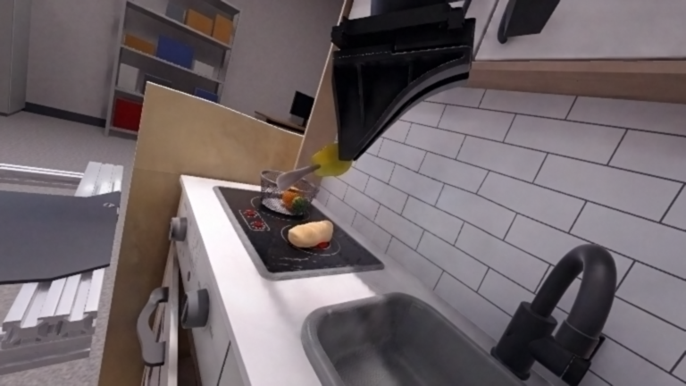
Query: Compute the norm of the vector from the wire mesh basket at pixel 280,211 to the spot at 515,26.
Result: Roughly 0.381 m
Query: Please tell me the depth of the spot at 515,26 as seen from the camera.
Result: Roughly 0.198 m
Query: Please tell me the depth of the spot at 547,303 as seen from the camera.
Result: Roughly 0.248 m
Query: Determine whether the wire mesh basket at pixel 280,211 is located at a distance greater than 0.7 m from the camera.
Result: No
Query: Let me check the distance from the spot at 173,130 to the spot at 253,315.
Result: Roughly 0.379 m
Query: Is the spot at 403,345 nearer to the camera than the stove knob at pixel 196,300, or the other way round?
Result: The stove knob at pixel 196,300
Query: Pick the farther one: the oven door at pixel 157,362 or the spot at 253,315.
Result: The oven door at pixel 157,362
